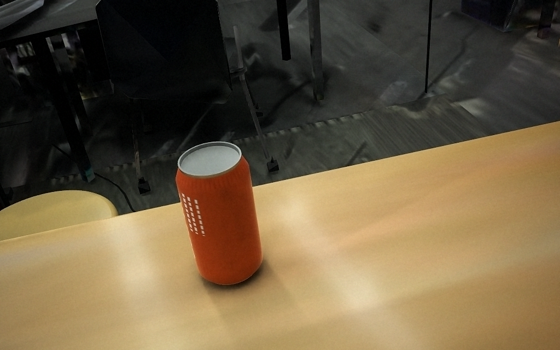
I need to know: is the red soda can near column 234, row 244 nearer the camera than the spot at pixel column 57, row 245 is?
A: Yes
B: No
A
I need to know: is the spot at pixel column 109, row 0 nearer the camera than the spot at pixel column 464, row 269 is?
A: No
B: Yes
A
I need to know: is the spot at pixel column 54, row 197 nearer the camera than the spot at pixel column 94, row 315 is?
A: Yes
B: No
B
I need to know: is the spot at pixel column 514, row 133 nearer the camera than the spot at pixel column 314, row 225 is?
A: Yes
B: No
B
